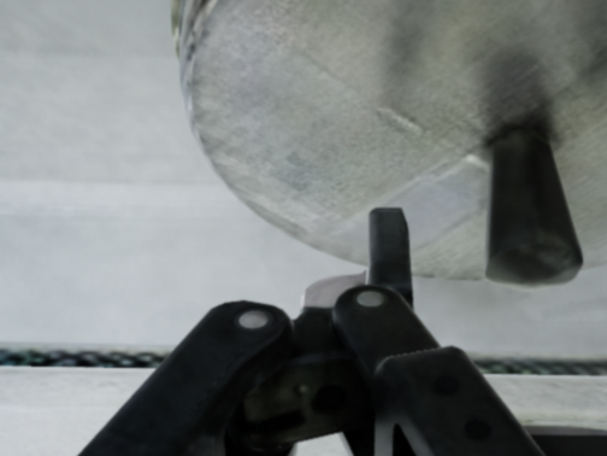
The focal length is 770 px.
* **pixel <142, 31> separation from fingertips:** 183 mm
* **pixel <23, 345> separation from fingertips:** 252 mm
